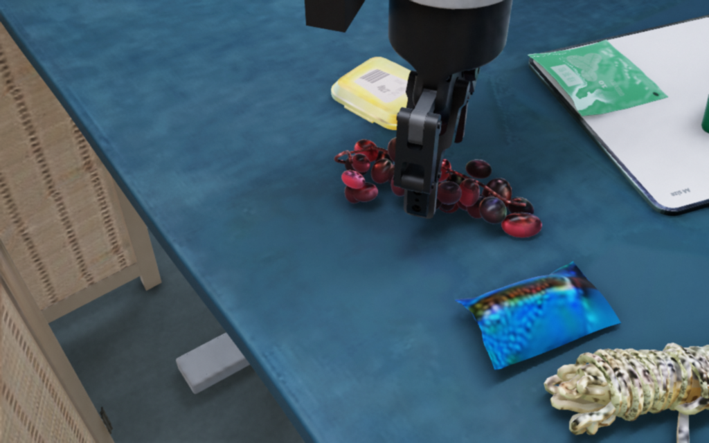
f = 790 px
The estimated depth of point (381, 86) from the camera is 69.9 centimetres.
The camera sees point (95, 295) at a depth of 147.0 centimetres.
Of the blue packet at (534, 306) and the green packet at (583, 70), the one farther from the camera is the green packet.
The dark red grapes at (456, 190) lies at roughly 56.4 centimetres from the camera.
